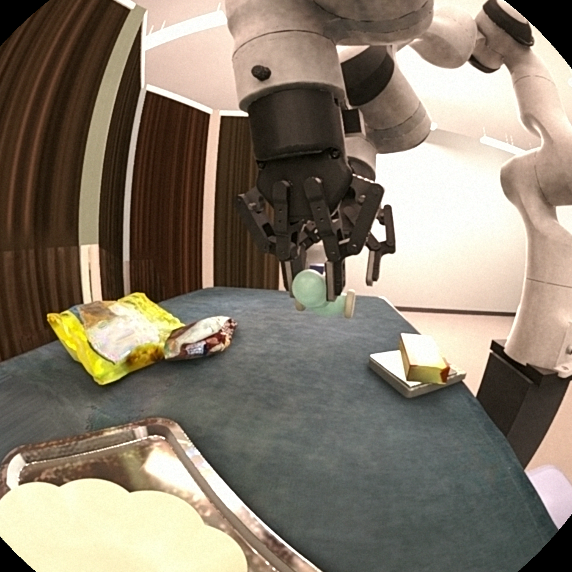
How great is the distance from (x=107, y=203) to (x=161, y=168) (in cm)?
55.7

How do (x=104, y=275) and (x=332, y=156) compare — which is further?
(x=104, y=275)

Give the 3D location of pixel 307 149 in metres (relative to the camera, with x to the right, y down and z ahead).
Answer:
(0.015, -0.093, 0.157)

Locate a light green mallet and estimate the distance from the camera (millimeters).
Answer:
(313, 291), 204 millimeters

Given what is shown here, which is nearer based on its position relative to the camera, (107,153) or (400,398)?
(400,398)

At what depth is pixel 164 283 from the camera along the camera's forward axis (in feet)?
3.925

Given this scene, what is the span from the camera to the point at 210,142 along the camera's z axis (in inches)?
50.64

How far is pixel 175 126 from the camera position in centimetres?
107.8

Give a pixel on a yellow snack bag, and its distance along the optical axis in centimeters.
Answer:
(139, 334), 30.1 centimeters

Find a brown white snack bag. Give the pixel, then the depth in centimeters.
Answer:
(198,340), 35.9 centimeters

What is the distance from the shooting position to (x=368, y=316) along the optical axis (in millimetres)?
636

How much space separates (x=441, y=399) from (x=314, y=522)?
0.223m

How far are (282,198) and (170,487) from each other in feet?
0.784

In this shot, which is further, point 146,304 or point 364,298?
point 364,298

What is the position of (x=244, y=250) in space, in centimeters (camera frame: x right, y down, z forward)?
(-24.2, -20.8, 145.6)

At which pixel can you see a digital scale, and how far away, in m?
[393,368], 0.311 m

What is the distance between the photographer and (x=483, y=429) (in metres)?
0.186

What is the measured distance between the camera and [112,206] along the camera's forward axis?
70.7cm

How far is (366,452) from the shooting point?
0.185 metres

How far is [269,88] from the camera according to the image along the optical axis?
0.445 ft

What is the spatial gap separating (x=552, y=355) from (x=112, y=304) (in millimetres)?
696
